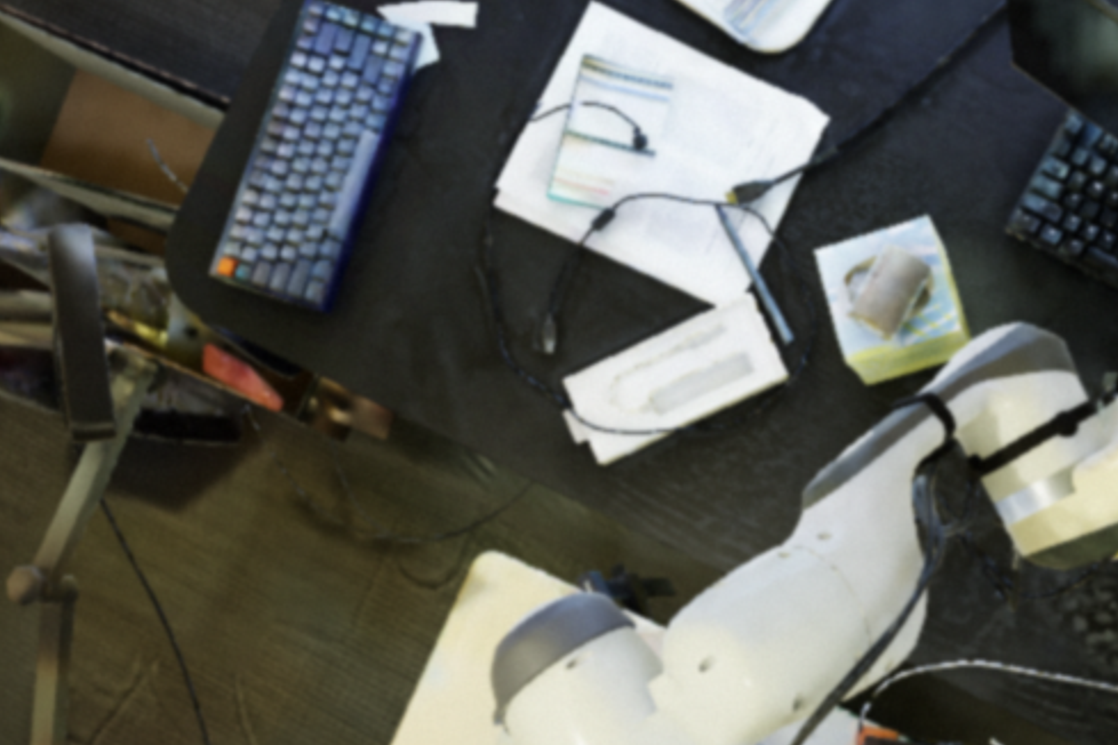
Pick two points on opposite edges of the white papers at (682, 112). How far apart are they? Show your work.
Physical size ≈ 15.3 cm
Edge pixels: (644, 194), (708, 57)
Size in the image = √((708 - 644)² + (194 - 57)²) = 151 px
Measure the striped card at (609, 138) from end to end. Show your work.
Physical size ≈ 14.6 cm
Edge pixels: (592, 207), (628, 68)
Size in the image = √((628 - 592)² + (207 - 68)²) = 144 px
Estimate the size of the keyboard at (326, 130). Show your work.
Physical size ≈ 30.5 cm
Edge pixels: (269, 294), (366, 16)
Size in the image = √((366 - 269)² + (294 - 16)²) = 294 px
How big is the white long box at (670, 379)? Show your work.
Physical size ≈ 20.4 cm
Edge pixels: (583, 420), (769, 334)
Size in the image = √((769 - 583)² + (420 - 334)²) = 205 px
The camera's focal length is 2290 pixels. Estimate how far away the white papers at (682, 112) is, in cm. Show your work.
Distance from the camera = focal length × physical size / size in the image = 2290 × 15.3 / 151 = 232.0 cm
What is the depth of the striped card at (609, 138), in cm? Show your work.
Distance from the camera = focal length × physical size / size in the image = 2290 × 14.6 / 144 = 232.2 cm
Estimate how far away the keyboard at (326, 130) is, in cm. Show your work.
Distance from the camera = focal length × physical size / size in the image = 2290 × 30.5 / 294 = 237.6 cm
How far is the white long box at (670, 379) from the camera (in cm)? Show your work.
Distance from the camera = focal length × physical size / size in the image = 2290 × 20.4 / 205 = 227.9 cm
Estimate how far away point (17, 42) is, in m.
3.13
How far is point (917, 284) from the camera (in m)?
2.07
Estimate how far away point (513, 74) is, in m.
2.36
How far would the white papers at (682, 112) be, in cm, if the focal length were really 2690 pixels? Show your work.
Distance from the camera = focal length × physical size / size in the image = 2690 × 15.3 / 151 = 272.6 cm
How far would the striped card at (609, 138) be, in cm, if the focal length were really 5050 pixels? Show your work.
Distance from the camera = focal length × physical size / size in the image = 5050 × 14.6 / 144 = 512.0 cm
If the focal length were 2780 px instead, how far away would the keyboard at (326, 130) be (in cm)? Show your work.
Distance from the camera = focal length × physical size / size in the image = 2780 × 30.5 / 294 = 288.4 cm
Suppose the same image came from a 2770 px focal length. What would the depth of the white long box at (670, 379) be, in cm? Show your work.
Distance from the camera = focal length × physical size / size in the image = 2770 × 20.4 / 205 = 275.6 cm
